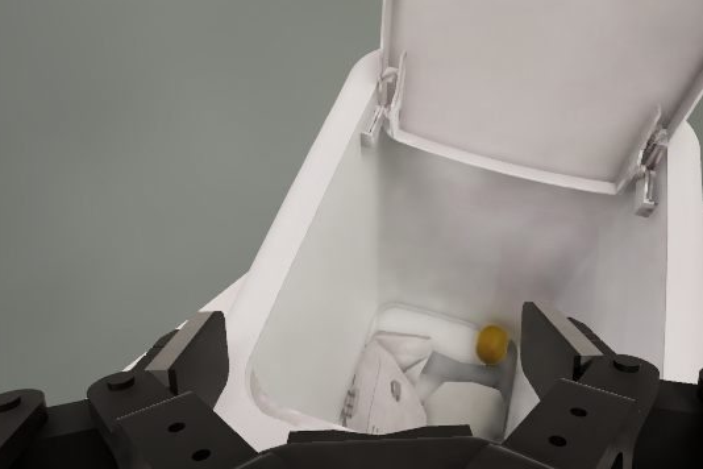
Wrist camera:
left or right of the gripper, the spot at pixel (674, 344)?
Right
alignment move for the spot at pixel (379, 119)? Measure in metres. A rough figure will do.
Right 0.01 meters, then up 0.06 meters
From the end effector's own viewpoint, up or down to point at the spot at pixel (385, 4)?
Up
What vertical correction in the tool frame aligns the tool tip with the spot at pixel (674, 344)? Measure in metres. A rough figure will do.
Down 0.03 meters
